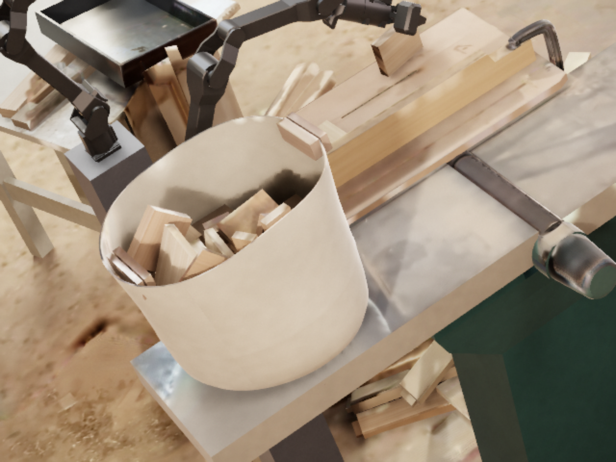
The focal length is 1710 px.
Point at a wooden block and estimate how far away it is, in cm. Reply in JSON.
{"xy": [396, 50], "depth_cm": 357.5}
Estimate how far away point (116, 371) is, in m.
4.446
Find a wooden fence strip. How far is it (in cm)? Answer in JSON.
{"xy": [370, 137], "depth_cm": 335.4}
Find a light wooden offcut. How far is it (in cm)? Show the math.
Pixel: (441, 360)
Opposite edges: (413, 365), (436, 384)
Span in the image = sqrt((436 - 413)**2 + (384 - 365)**2) = 30 px
Actual span ~ 7.2 cm
Distance = focal length * actual span / span in the image = 1710 * 7.2 / 30 = 410.4 cm
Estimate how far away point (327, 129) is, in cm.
349.2
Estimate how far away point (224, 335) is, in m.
2.865
